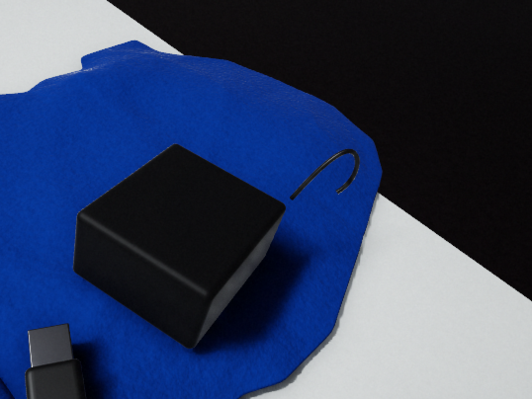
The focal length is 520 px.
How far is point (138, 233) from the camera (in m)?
0.16
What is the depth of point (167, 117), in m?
0.27
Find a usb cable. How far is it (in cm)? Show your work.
Pixel: (61, 383)
Endpoints: (25, 382), (82, 374)
Apparent size = sqrt((82 - 25)^2 + (382 - 374)^2) = 58 px
Physical size ≈ 1.5 cm
Depth = focal length * physical size / apparent size = 520 * 1.5 / 58 = 13.4 cm
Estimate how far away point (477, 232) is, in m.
1.43
